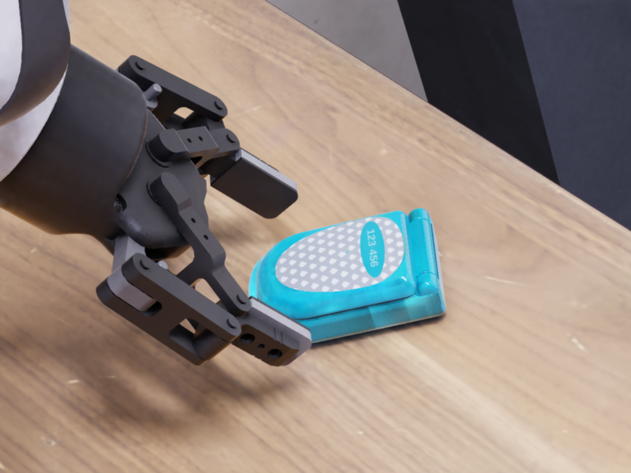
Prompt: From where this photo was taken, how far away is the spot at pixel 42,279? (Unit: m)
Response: About 1.172 m.

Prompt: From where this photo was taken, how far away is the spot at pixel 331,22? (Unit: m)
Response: About 2.320 m.

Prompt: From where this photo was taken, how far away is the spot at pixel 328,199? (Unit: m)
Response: About 1.161 m.

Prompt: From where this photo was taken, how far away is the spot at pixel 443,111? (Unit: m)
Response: About 1.780 m.

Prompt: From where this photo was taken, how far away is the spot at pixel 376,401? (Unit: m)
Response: About 1.066 m.

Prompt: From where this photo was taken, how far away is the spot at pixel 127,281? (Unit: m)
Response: About 0.993 m.

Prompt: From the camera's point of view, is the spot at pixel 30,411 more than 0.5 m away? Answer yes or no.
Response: Yes.

